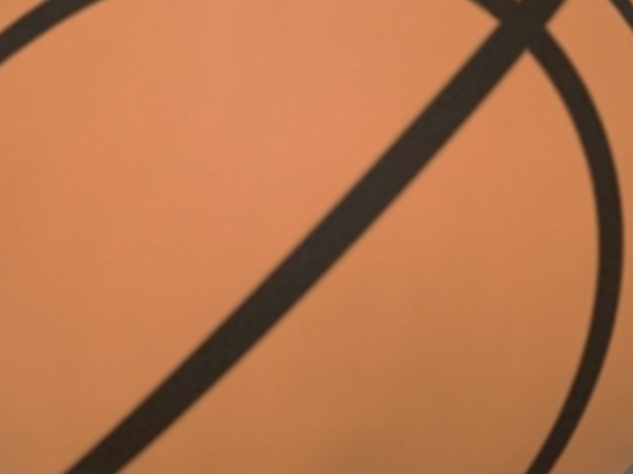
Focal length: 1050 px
**Question:** What's the range from the camera to the orange ball at (399, 338)? Answer in centimetres. Leave out the unit.
**Answer:** 10

**Question:** What's the range from the camera to pixel (328, 298)? Answer in centimetres. Leave out the unit.
**Answer:** 10

**Question:** What's the range from the camera to pixel (174, 430)? Answer in centimetres. Leave out the unit.
**Answer:** 10

**Question:** What's the range from the camera to pixel (617, 17)? Answer in centimetres. Leave out the unit.
**Answer:** 11

**Question:** What's the range from the camera to pixel (612, 295)? Answer in centimetres. Leave out the unit.
**Answer:** 11

